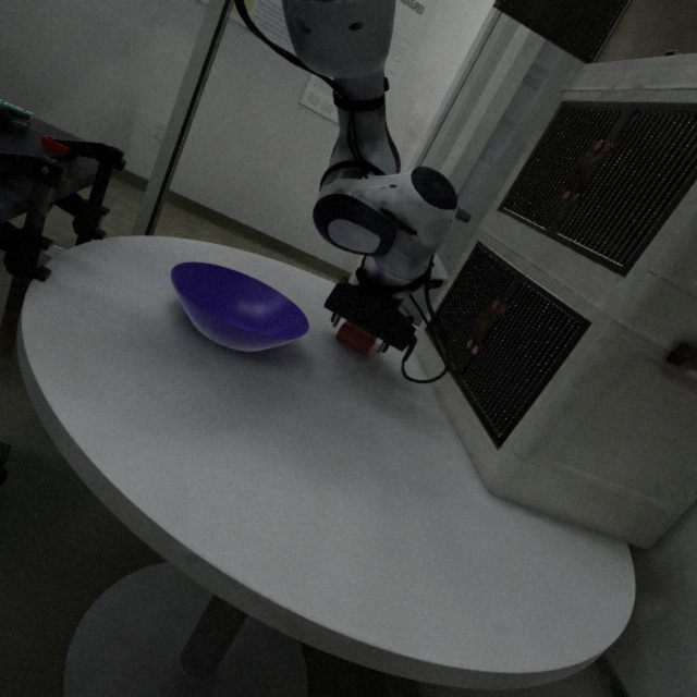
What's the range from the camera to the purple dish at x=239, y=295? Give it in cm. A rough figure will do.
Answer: 79cm from the camera.
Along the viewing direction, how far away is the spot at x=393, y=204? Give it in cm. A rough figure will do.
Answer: The depth is 63cm.
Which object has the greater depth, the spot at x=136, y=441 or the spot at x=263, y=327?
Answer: Probably the spot at x=263, y=327.
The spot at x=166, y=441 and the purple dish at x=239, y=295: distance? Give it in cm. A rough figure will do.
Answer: Around 36cm.
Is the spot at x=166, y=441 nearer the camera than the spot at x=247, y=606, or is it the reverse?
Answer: Closer: the spot at x=247, y=606
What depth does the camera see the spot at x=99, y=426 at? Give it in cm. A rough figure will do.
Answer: Its depth is about 45cm.
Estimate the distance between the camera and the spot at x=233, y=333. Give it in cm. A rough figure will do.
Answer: 63cm from the camera.
